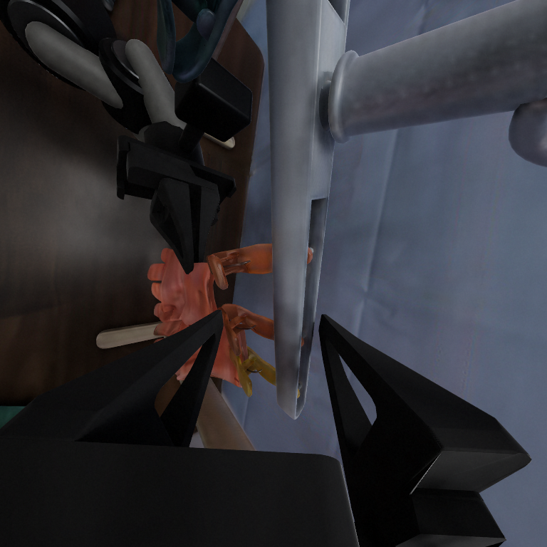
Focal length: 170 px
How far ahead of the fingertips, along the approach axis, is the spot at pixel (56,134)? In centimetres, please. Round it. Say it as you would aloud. Twenty-one centimetres
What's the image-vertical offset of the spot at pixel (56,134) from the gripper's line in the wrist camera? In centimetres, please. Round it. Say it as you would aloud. Fourteen centimetres up
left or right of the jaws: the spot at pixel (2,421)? Left
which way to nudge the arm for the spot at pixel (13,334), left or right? Left
